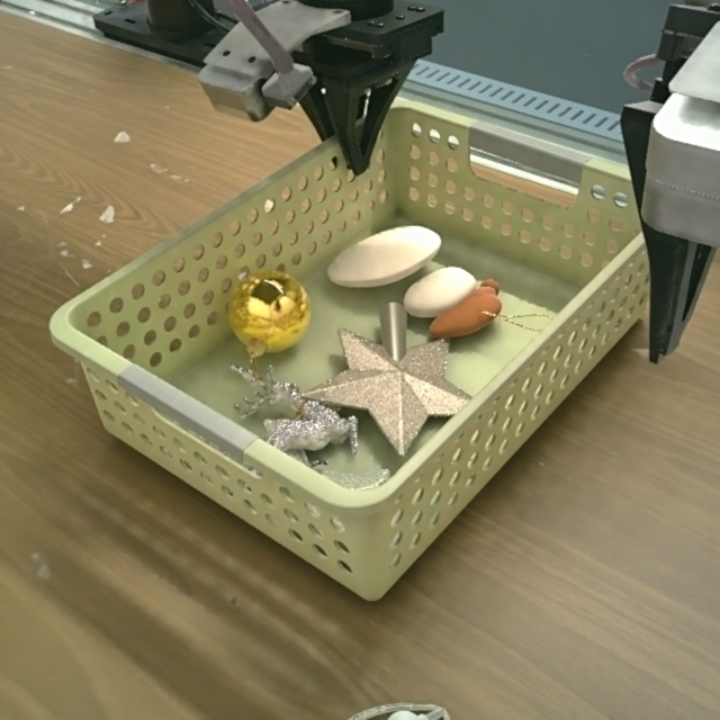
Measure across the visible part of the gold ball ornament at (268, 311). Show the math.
Actual size: about 4.7 cm
Edge pixels: (238, 338), (300, 284)
Size in pixels = sqrt((300 - 238)^2 + (338 - 284)^2) = 82 px
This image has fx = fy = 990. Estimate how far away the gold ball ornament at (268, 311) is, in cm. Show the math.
Depth = focal length * actual size / size in pixels = 990 * 4.7 / 82 = 56.7 cm
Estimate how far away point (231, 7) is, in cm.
100.7
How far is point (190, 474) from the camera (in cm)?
50.0
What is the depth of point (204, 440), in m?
0.520
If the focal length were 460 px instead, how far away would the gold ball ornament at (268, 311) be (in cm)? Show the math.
Depth = focal length * actual size / size in pixels = 460 * 4.7 / 82 = 26.4 cm
